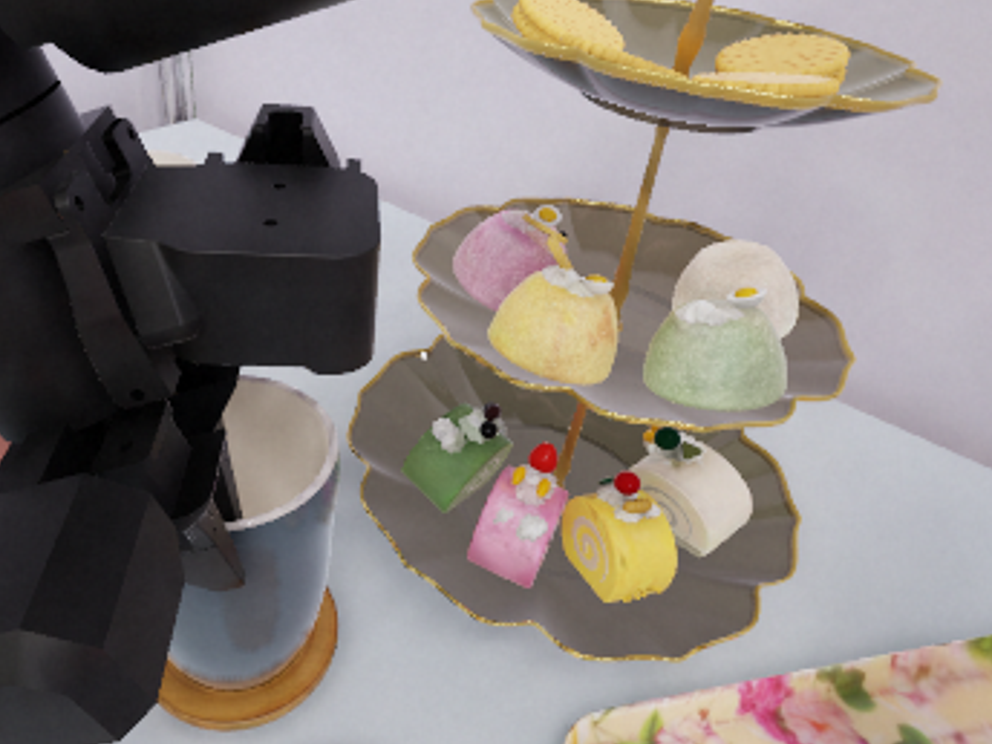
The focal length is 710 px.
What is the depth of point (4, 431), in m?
0.165
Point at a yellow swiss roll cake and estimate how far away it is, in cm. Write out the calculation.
Position in the image: (612, 560)
Edges: (588, 493), (654, 592)
Size in the image = sqrt((654 - 588)**2 + (592 - 493)**2) = 119 px
True size ~ 5.6 cm
Distance = focal length * true size / size in the image = 710 * 5.6 / 119 = 33.4 cm
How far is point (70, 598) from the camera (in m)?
0.117
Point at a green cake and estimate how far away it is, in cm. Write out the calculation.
Position in the image: (474, 459)
Edges: (421, 490), (501, 409)
Size in the image = sqrt((501 - 421)**2 + (490 - 409)**2) = 114 px
True size ~ 6.2 cm
Distance = focal length * true size / size in the image = 710 * 6.2 / 114 = 38.6 cm
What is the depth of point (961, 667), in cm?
35.2
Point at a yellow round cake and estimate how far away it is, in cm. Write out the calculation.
Position in the image: (546, 333)
Edges: (516, 286), (613, 356)
Size in the image = sqrt((613 - 516)**2 + (356 - 286)**2) = 120 px
True size ~ 5.0 cm
Distance = focal length * true size / size in the image = 710 * 5.0 / 120 = 29.6 cm
